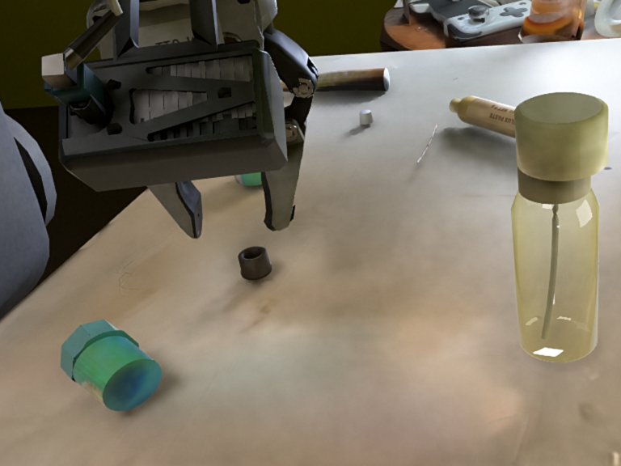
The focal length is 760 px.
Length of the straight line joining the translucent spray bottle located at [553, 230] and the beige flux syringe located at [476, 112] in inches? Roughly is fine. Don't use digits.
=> Nine inches
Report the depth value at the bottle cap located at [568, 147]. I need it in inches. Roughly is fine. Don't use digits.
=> Ten inches
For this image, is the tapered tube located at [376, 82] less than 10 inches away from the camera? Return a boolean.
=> False
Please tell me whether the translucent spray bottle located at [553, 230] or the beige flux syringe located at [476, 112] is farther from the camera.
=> The beige flux syringe
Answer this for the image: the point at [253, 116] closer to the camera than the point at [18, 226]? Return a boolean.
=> True
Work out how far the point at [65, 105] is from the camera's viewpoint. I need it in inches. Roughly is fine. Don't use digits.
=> Nine inches
